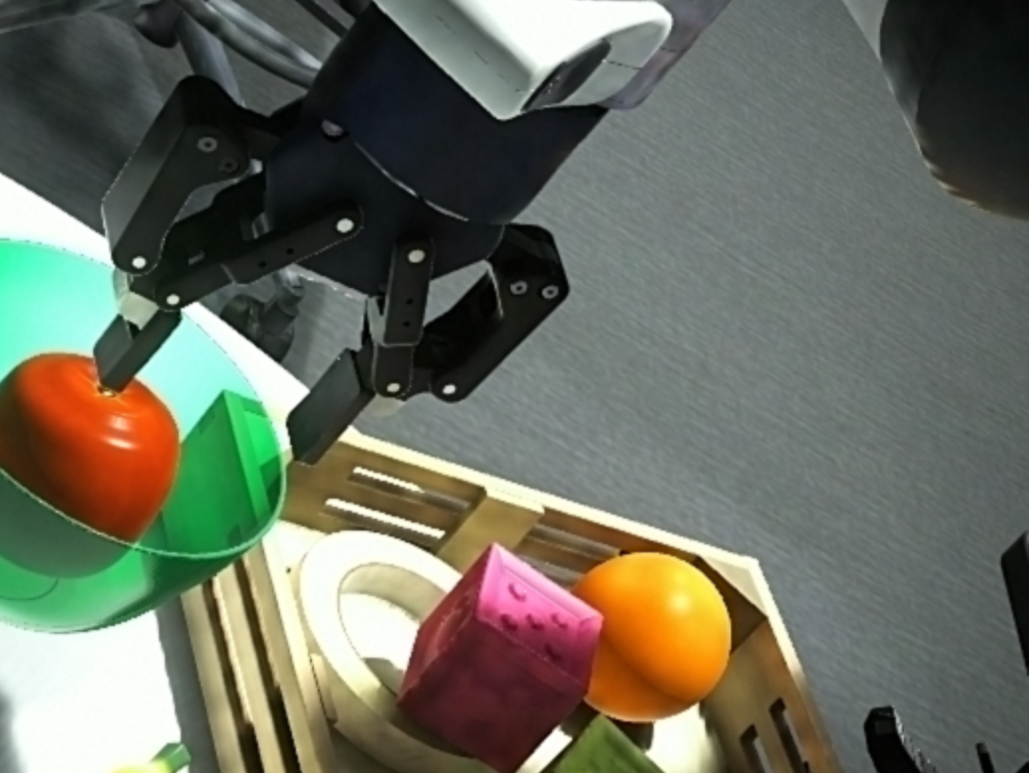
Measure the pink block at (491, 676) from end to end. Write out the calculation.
Real span: about 7.3 cm
Endpoints: (449, 741), (553, 584)
Apparent span = sqrt((553 - 449)^2 + (741 - 584)^2) = 188 px
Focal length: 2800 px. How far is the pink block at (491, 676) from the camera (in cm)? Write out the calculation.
Distance from the camera = focal length * real span / apparent span = 2800 * 7.3 / 188 = 108.7 cm
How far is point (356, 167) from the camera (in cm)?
81.6
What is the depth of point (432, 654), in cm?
105.8
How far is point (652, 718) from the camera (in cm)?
113.9
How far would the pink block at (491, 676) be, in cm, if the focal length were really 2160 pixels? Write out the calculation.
Distance from the camera = focal length * real span / apparent span = 2160 * 7.3 / 188 = 83.9 cm
